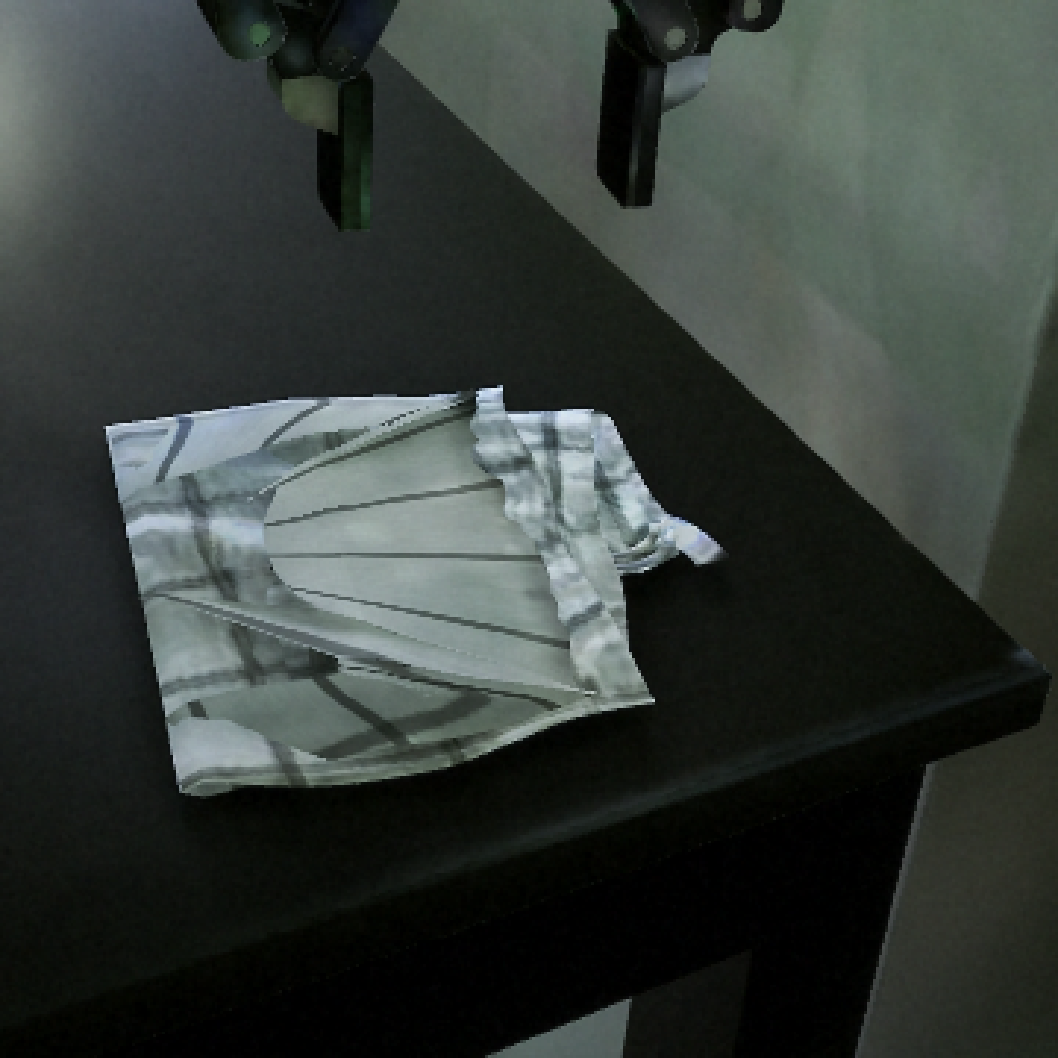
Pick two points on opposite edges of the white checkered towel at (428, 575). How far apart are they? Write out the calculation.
Physical size ≈ 14.8 cm
Opposite edges: (147, 617), (704, 534)
Size in the image = sqrt((704 - 147)^2 + (617 - 534)^2) = 563 px
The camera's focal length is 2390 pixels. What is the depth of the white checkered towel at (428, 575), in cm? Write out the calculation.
Distance from the camera = focal length * physical size / size in the image = 2390 * 14.8 / 563 = 62.8 cm
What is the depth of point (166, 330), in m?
0.694
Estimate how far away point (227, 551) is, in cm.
60.5
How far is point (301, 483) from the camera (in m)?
0.625
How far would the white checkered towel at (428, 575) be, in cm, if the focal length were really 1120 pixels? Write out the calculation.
Distance from the camera = focal length * physical size / size in the image = 1120 * 14.8 / 563 = 29.4 cm
